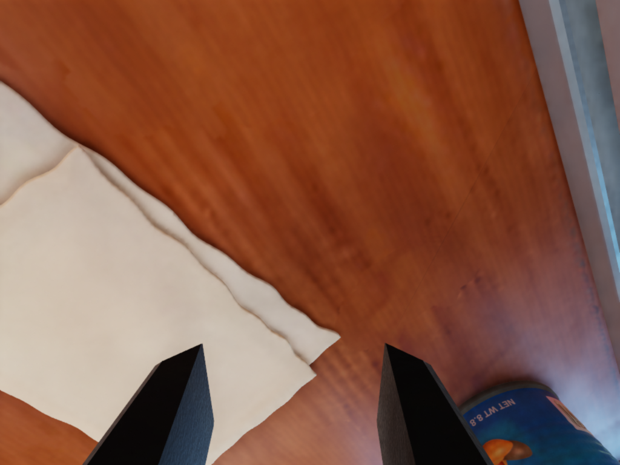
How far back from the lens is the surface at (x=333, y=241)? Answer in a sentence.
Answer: The depth is 13.1 cm.
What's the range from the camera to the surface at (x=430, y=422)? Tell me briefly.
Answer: About 7.2 cm.
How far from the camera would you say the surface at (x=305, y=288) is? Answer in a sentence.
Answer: It's about 13.6 cm away.
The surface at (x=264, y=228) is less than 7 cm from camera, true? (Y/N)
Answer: N.
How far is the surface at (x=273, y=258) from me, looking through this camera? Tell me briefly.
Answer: Roughly 12.9 cm from the viewpoint.
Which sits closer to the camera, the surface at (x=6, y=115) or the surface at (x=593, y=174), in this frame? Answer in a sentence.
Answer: The surface at (x=6, y=115) is closer to the camera.
